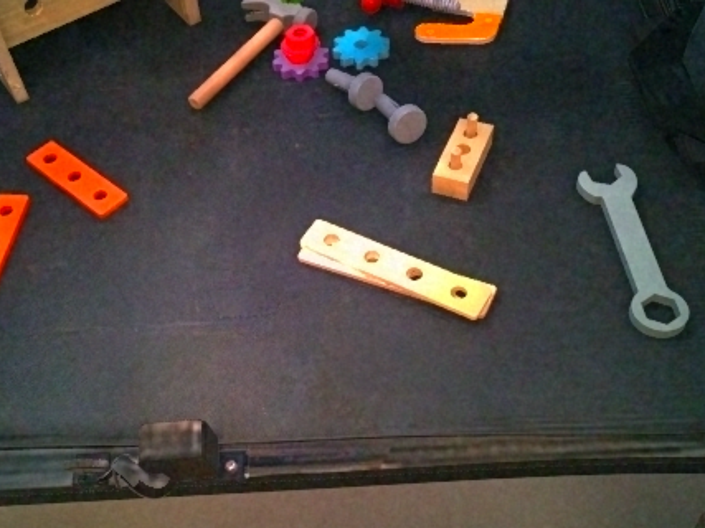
- the rectangular block at [459, 160]_width: 34 mm
- 3D distance between the rectangular block at [459, 160] and the grey wrench at [644, 287]: 170 mm
- the hammer at [261, 12] distance from viewpoint: 870 mm
